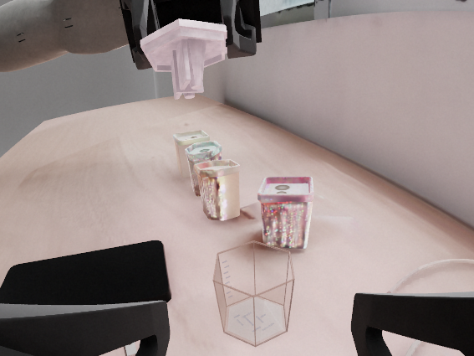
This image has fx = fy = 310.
Projected onto the approach axis, the distance from the fingertips to the pink glittery container @ (x=277, y=224) comes to 13.9 centimetres.
To touch the spot at (x=68, y=12), the robot must shift its gripper 20.7 centimetres to the left, 23.1 centimetres up and 18.3 centimetres forward.
Aligning the fingers with the pink glittery container @ (x=277, y=224), as seen in the wrist camera, takes a vertical move of 0.6 centimetres up.
Seen from the wrist camera, the pink glittery container @ (x=277, y=224) is offset from the fingertips by 1.6 centimetres to the right.
To be in line with the spot at (x=34, y=276), the fingertips should slide 18.0 centimetres to the left.
The spot at (x=34, y=276) lies ahead of the gripper tips, along the gripper axis, by 9.9 centimetres.
